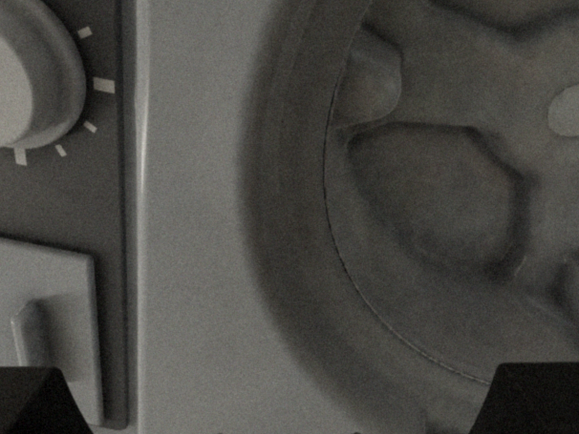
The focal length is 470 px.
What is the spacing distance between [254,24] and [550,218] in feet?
0.675

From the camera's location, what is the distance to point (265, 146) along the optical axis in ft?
0.461

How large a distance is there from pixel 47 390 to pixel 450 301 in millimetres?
238

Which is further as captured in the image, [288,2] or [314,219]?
[314,219]

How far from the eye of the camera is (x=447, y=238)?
282mm

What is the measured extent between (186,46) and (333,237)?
0.092m

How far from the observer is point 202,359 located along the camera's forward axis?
178 millimetres

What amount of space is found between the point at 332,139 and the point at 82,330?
0.434 ft

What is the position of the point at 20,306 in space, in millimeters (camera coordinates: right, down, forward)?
(-108, 36, 189)

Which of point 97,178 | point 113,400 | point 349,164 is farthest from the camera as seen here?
point 349,164

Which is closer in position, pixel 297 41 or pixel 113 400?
pixel 297 41

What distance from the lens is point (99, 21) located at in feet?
0.439

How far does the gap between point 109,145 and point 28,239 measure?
0.183 ft

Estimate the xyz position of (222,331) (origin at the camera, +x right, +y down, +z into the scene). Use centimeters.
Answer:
(-2.4, 4.1, 16.9)

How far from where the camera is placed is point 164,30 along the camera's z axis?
0.119 meters

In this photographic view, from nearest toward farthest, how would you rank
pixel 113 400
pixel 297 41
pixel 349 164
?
1. pixel 297 41
2. pixel 113 400
3. pixel 349 164

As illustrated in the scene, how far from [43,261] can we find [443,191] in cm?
20.3

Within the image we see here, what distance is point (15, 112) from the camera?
0.130 meters

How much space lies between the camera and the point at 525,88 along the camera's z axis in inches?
8.64

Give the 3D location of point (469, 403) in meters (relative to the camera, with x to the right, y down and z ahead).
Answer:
(0.081, 0.084, 0.213)

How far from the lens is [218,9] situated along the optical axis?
11.5 cm

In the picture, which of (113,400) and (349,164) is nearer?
(113,400)

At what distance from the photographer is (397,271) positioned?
0.249m
